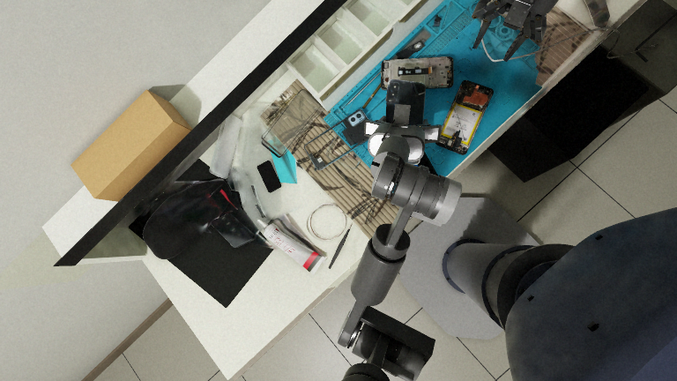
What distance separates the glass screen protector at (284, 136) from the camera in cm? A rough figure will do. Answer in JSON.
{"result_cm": 90}
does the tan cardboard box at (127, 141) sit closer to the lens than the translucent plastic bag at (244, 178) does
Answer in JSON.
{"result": true}
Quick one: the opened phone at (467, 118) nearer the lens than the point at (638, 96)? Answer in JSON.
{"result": true}
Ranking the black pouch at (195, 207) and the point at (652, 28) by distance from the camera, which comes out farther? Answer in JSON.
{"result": "point at (652, 28)"}
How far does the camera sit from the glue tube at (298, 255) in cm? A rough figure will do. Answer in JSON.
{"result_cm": 85}
